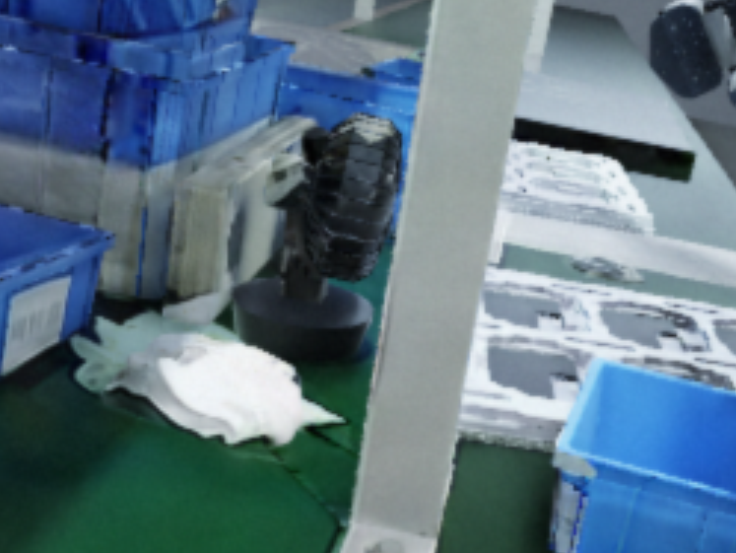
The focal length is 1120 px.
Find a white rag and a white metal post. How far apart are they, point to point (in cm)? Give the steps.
White rag: at (252, 406), depth ≈ 58.8 cm
White metal post: at (421, 406), depth ≈ 49.8 cm
Difference across the image ≈ 9.6 cm
Depth difference = 58.8 - 49.8 = 9.0 cm
Distance = sqrt(difference across the image^2 + depth difference^2) = sqrt(9.6^2 + 9.0^2) = 13.2 cm
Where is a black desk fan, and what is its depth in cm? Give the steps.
Position in the image: (341, 170)
Edges: (290, 360), (341, 121)
Size in pixels = sqrt((341 - 290)^2 + (360 - 121)^2) = 244 px
Real size ≈ 14.9 cm
Distance from the camera = focal length * real size / size in pixels = 1120 * 14.9 / 244 = 68.4 cm
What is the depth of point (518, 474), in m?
0.600
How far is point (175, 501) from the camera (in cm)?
51.2
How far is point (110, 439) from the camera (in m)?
0.555
